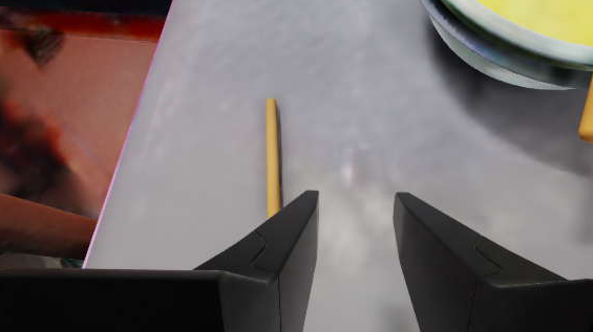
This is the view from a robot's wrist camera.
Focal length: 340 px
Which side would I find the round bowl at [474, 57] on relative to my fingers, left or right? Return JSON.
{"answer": "right"}
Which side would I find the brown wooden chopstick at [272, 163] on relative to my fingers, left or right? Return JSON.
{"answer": "left"}
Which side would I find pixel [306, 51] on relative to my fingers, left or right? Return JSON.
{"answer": "left"}
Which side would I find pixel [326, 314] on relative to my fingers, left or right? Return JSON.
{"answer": "left"}
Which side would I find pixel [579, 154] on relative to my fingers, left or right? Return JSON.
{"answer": "right"}
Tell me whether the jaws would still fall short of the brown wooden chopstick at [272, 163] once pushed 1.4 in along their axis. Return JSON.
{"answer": true}
